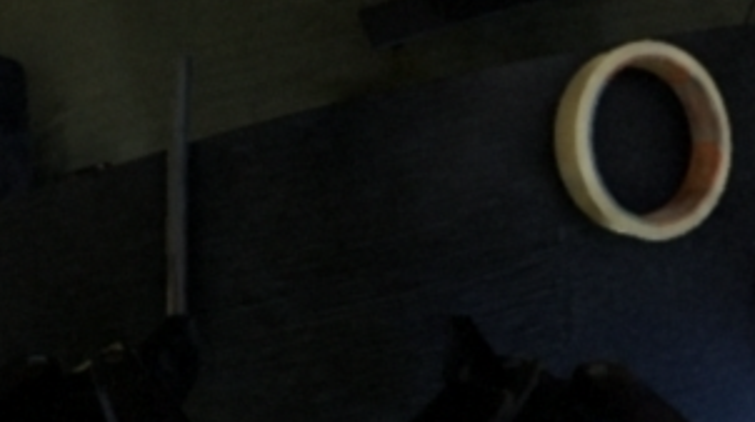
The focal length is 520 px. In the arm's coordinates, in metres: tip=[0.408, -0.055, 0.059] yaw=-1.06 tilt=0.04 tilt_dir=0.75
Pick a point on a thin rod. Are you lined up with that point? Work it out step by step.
Thin rod: pixel (178, 68)
Spot straight below the gripper: (329, 283)
Gap right in the image ≈ -0.069 m
Gap up in the image ≈ 0.100 m
Image right, in the arm's axes = (cos(yaw), sin(yaw)) = (cos(-1.06), sin(-1.06)) = (0.489, -0.872)
Image up, in the arm's axes = (-sin(yaw), cos(yaw)) = (0.872, 0.489)
Move = gap right × image right + gap up × image up = -0.069 × (0.489, -0.872) + 0.100 × (0.872, 0.489) = (0.053, 0.109) m
Goal = tip + move = (0.408, -0.055) + (0.053, 0.109) = (0.461, 0.054) m
Distance to move = √(0.053² + 0.109²) = 0.121 m
Lined up (within 0.02 m)? 0.121 ≥ 0.02, so no
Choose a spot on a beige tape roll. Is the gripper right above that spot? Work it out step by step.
Beige tape roll: pixel (666, 225)
Spot straight below the gripper: (329, 283)
Gap right in the image ≈ 0.158 m
Gap up in the image ≈ 0.028 m
Image right, in the arm's axes = (cos(yaw), sin(yaw)) = (cos(-1.06), sin(-1.06)) = (0.489, -0.872)
Image up, in the arm's axes = (-sin(yaw), cos(yaw)) = (0.872, 0.489)
Move = gap right × image right + gap up × image up = 0.158 × (0.489, -0.872) + 0.028 × (0.872, 0.489) = (0.102, -0.124) m
Goal = tip + move = (0.408, -0.055) + (0.102, -0.124) = (0.510, -0.179) m
Distance to move = √(0.102² + (-0.124)²) = 0.161 m
Lined up (within 0.02 m)? 0.161 ≥ 0.02, so no
